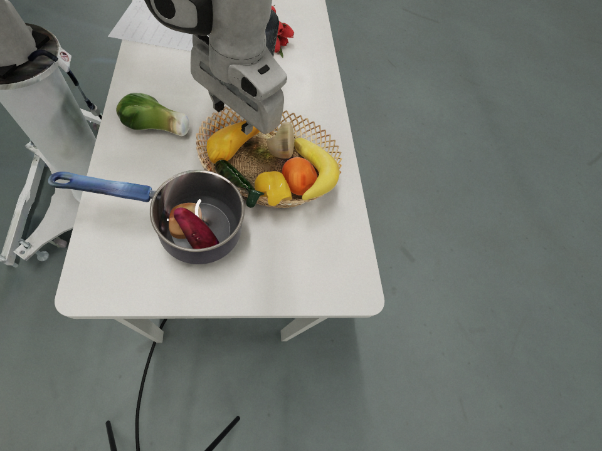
The range from the camera to the yellow banana is 59.4 centimetres.
Tip to tip, the green leafy vegetable measures about 16.6 centimetres.
